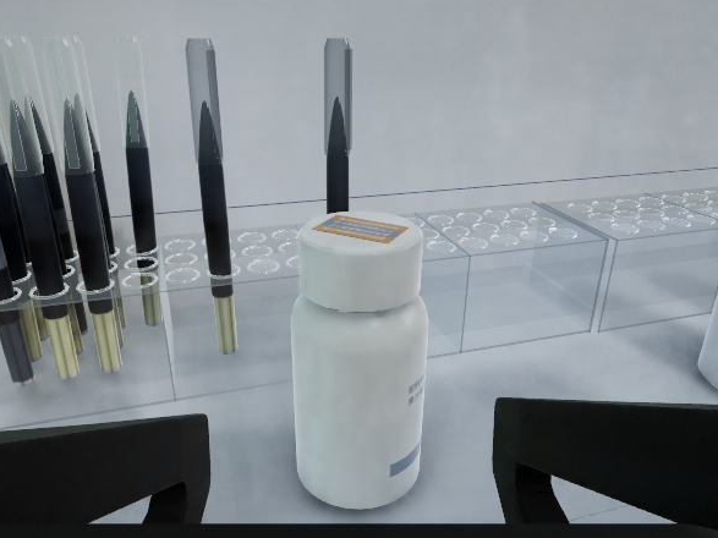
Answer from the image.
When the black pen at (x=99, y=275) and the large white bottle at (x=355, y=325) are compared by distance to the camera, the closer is the large white bottle.
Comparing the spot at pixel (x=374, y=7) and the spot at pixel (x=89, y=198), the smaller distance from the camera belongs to the spot at pixel (x=89, y=198).
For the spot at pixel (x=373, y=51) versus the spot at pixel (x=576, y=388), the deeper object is the spot at pixel (x=373, y=51).
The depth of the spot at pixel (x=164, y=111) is 14.1 in.
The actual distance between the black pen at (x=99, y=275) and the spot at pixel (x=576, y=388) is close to 8.5 in.
